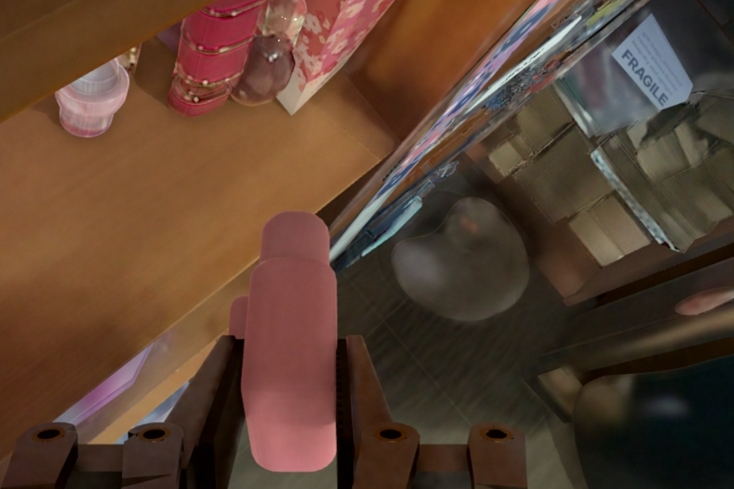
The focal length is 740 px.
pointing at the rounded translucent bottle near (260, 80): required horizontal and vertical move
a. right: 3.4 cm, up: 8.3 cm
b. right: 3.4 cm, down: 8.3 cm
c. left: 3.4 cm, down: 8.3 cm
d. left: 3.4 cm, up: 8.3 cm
d. left: 3.4 cm, up: 8.3 cm
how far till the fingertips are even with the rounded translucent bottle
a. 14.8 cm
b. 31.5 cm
b. 31.5 cm
